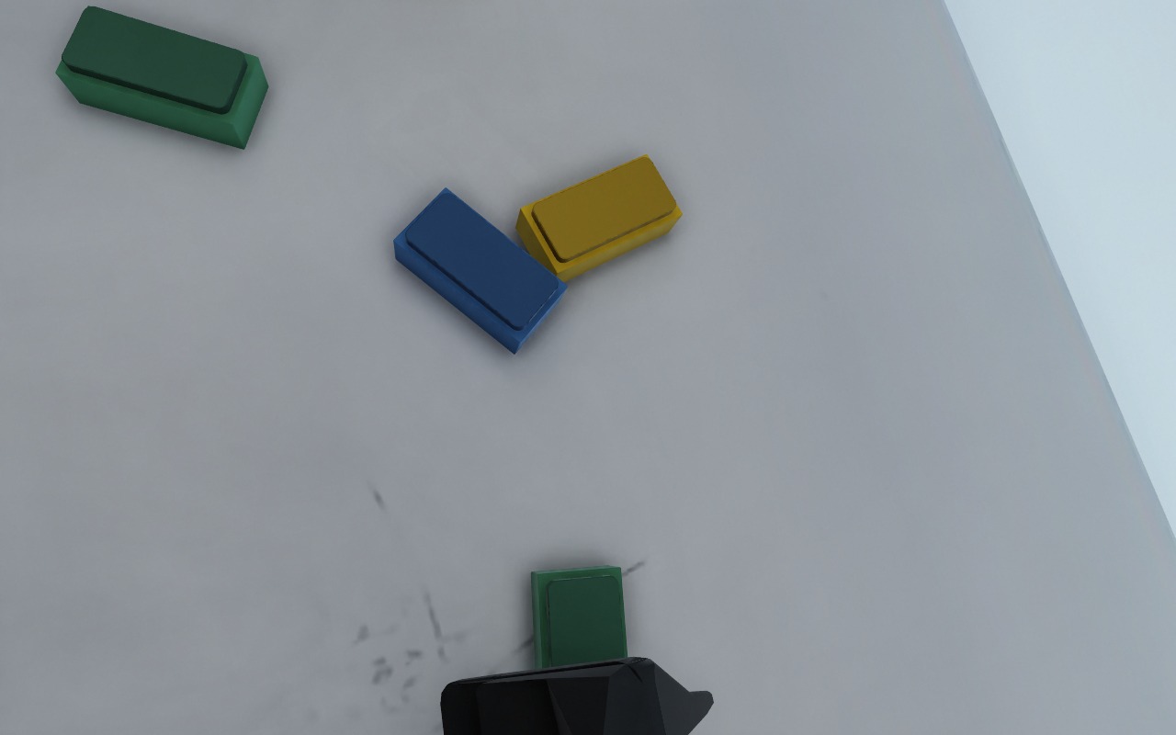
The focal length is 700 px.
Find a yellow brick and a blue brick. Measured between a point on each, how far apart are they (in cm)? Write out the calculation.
Yellow brick: pixel (579, 210), depth ≈ 28.8 cm
Blue brick: pixel (495, 305), depth ≈ 27.1 cm
Gap in the image plane ≈ 5.2 cm
Depth gap = 28.8 − 27.1 = 1.7 cm
Straight-line distance = √(gap in the image plane² + depth gap²) = √(5.2² + 1.7²) = 5.5 cm
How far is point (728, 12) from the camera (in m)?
0.36
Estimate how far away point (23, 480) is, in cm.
24.4
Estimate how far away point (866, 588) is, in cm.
30.2
